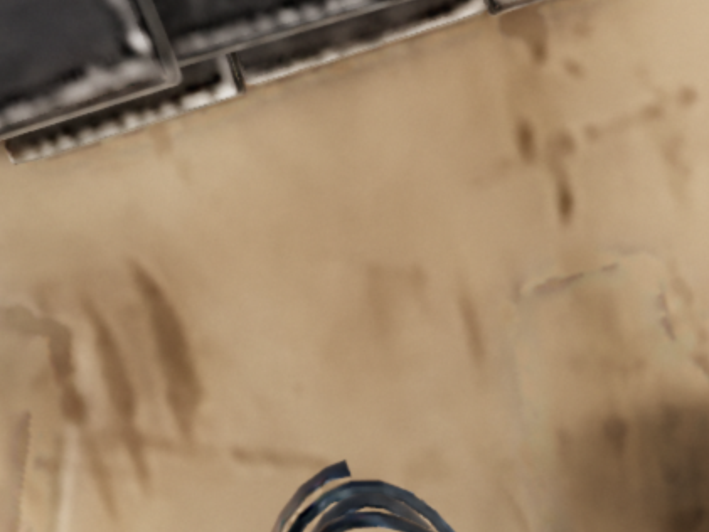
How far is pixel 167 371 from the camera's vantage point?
17.9 centimetres

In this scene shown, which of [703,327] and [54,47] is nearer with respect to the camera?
[54,47]

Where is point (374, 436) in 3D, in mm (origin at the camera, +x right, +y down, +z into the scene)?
(4, 32, 180)

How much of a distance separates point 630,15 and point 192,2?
0.244 feet

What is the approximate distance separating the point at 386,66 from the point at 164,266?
0.054m

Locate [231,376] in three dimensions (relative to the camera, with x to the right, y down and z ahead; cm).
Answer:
(-2.3, 2.0, 17.8)

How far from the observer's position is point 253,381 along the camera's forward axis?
0.585 ft

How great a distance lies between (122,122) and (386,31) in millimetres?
45

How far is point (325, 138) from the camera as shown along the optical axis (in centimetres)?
17.0

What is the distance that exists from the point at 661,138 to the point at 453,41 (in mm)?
40

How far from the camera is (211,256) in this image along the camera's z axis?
0.175 m

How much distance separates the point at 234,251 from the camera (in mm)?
174

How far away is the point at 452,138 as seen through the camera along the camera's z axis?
0.169 meters

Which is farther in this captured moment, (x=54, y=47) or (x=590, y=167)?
(x=590, y=167)

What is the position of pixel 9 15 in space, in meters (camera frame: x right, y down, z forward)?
(-0.047, -0.034, 0.133)

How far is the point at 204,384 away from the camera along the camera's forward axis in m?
0.179

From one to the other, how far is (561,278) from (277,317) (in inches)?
2.05

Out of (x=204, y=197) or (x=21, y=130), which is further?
(x=204, y=197)

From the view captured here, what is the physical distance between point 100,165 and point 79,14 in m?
0.044

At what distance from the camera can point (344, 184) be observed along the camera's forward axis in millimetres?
171

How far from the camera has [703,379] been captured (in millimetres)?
175
